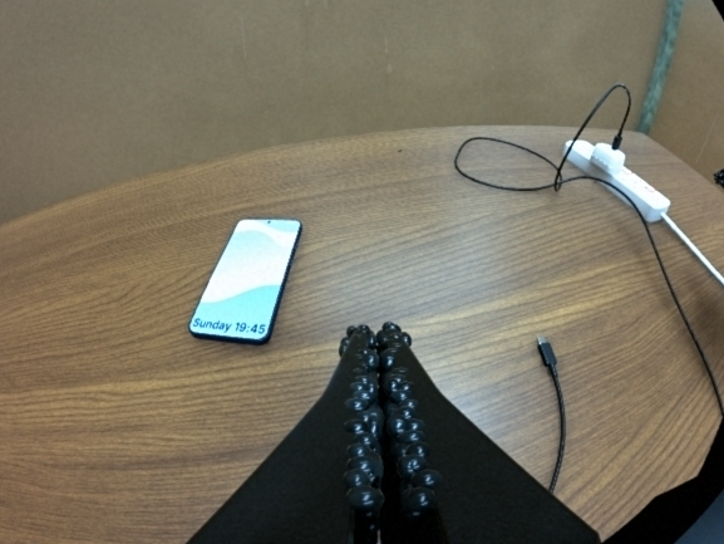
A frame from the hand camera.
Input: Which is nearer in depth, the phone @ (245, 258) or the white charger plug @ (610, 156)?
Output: The phone
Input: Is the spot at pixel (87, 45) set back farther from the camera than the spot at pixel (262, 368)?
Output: Yes
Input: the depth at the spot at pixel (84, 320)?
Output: 11.3 in
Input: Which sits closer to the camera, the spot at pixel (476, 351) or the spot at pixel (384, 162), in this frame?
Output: The spot at pixel (476, 351)
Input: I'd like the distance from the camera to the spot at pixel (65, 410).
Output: 8.6 in
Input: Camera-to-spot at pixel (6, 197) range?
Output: 16.1 in
